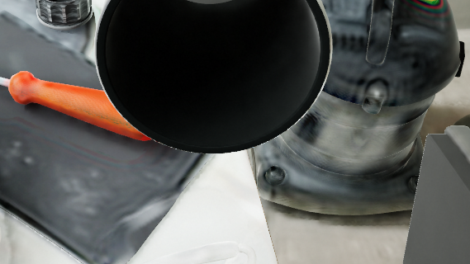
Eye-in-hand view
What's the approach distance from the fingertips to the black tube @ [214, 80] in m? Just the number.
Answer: 0.067
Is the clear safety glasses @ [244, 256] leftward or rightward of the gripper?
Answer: right
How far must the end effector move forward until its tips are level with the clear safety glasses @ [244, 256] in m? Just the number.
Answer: 0.206
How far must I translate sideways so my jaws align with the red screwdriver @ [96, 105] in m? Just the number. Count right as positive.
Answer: -0.053
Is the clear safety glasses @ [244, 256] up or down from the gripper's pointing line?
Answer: down
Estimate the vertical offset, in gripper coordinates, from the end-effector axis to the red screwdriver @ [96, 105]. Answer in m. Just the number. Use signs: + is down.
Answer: 0.141
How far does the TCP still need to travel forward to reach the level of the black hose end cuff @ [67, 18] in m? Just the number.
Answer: 0.416
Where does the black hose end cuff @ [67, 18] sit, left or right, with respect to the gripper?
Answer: left
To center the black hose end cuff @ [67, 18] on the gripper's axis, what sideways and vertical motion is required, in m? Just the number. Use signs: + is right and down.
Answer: -0.085, 0.118
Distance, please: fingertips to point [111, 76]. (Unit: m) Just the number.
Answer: 0.043
